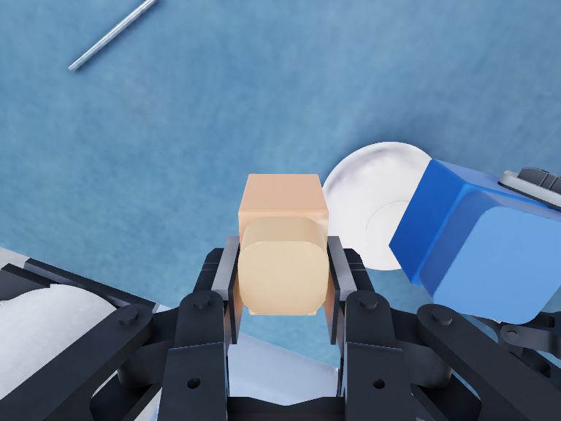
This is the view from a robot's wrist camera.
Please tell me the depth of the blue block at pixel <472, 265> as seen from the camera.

around 163 mm

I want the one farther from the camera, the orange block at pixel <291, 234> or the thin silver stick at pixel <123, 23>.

the thin silver stick

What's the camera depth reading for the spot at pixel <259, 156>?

around 308 mm

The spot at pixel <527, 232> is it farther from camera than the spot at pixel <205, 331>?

yes

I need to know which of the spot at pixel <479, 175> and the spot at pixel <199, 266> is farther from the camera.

the spot at pixel <199, 266>

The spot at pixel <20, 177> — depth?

around 321 mm

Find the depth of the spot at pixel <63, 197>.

around 328 mm

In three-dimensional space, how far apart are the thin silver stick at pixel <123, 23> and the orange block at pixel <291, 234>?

around 251 mm

